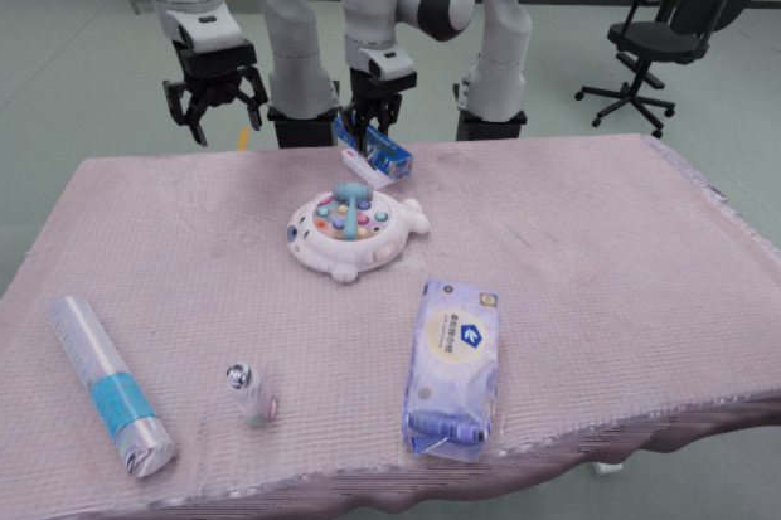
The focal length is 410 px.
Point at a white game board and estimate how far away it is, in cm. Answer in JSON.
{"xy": [316, 219], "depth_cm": 70.7}
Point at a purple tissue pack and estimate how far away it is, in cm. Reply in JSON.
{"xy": [446, 380], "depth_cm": 47.1}
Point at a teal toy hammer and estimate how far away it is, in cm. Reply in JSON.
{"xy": [350, 194], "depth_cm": 71.6}
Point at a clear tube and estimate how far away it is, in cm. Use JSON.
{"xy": [74, 330], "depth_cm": 53.6}
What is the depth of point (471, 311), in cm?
54.1
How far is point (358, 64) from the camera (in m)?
0.692
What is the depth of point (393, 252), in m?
0.698
